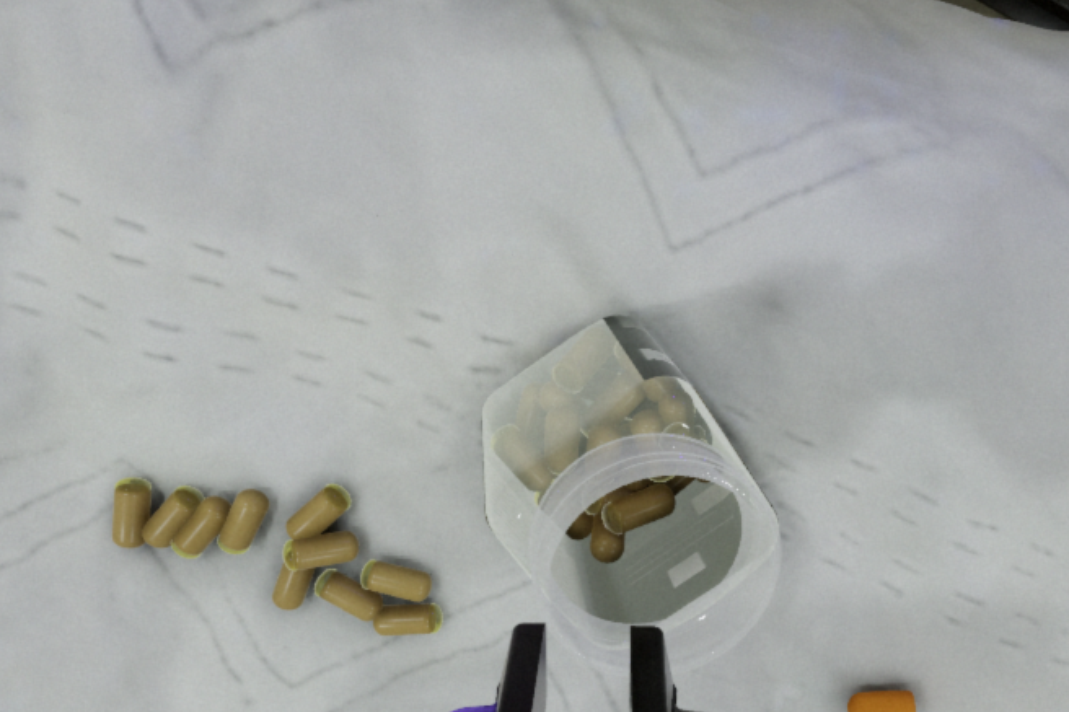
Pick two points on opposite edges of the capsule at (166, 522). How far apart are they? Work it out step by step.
Real size: about 2.7 cm
Edge pixels: (150, 545), (192, 487)
Apparent size = sqrt((192 - 150)^2 + (545 - 487)^2) = 72 px
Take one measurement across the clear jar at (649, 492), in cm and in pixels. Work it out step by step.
Real size: about 6.5 cm
Edge pixels: (526, 574), (729, 440)
Apparent size = sqrt((729 - 526)^2 + (574 - 440)^2) = 243 px
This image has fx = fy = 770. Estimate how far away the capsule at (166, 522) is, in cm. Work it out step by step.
Depth = focal length * real size / apparent size = 770 * 2.7 / 72 = 28.9 cm
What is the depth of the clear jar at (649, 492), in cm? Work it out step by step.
Depth = focal length * real size / apparent size = 770 * 6.5 / 243 = 20.6 cm
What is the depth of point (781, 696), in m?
0.329
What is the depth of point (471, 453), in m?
0.295
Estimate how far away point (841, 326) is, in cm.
26.4
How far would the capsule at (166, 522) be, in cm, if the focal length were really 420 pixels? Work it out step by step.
Depth = focal length * real size / apparent size = 420 * 2.7 / 72 = 15.8 cm
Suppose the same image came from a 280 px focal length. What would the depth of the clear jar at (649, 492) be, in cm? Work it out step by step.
Depth = focal length * real size / apparent size = 280 * 6.5 / 243 = 7.5 cm
